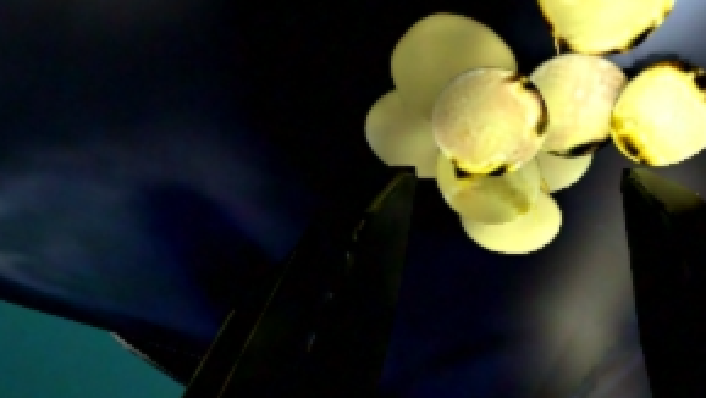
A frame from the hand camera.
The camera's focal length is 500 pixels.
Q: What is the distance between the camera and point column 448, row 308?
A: Maybe 205 mm.
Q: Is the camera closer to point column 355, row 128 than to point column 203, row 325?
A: yes
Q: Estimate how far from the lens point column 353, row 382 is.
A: I'd say 76 mm.
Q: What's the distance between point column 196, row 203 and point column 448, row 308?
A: About 98 mm apart.
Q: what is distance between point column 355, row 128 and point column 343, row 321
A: My estimate is 98 mm.
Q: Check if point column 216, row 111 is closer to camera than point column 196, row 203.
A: yes
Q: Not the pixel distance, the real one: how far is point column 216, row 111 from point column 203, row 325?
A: Somewhere around 109 mm.
